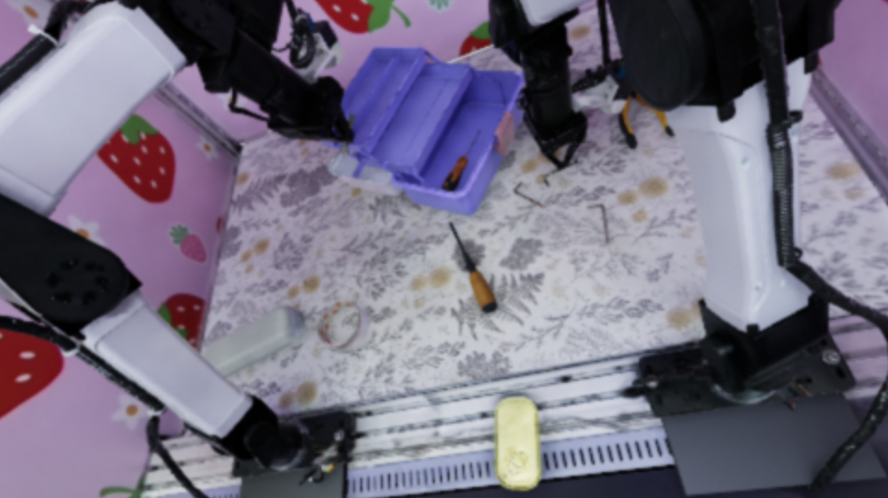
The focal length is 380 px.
**Question:** What's the minimum gripper opening that fits around the yellow sardine tin at [508, 417]?
A) 3.7 inches
B) 2.3 inches
**Answer:** B)

**Question:** Which one's nearer, the yellow sardine tin at [508, 417] or the pale container?
A) the pale container
B) the yellow sardine tin
**Answer:** B)

